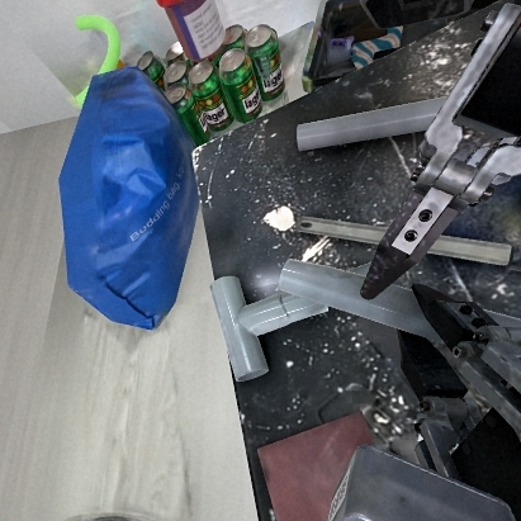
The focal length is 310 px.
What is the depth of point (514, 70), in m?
0.10
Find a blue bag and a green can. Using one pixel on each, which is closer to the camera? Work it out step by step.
Blue bag: at (118, 237), depth ≈ 49.3 cm
Green can: at (174, 93), depth ≈ 60.7 cm
Comparison: 49.3 < 60.7
Closer: blue bag
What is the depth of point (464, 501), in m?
0.08
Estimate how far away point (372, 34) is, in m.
0.53
